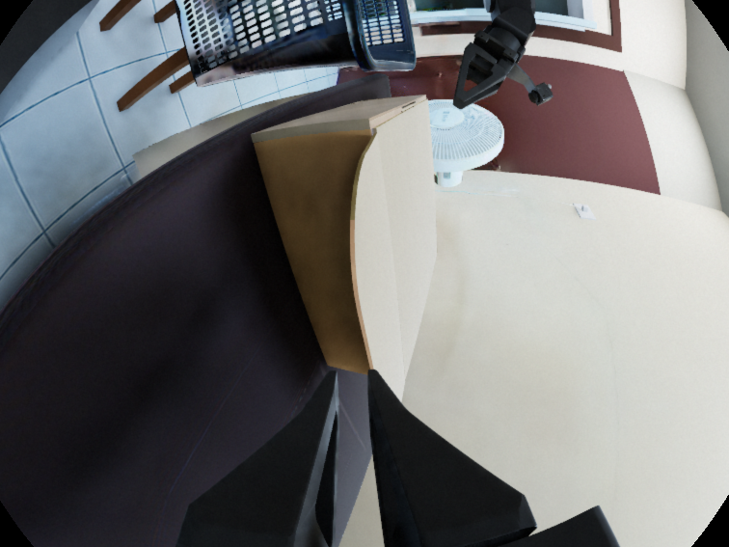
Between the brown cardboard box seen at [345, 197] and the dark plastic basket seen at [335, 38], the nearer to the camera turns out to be the brown cardboard box.
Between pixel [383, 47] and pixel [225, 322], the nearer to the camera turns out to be pixel [225, 322].
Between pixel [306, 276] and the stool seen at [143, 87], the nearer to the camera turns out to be pixel [306, 276].
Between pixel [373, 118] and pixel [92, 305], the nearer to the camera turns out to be pixel [92, 305].
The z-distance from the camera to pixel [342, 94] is 25.5 cm.
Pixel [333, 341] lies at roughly 24.3 cm from the camera.
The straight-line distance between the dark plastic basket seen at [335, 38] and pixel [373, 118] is 28.5 cm.
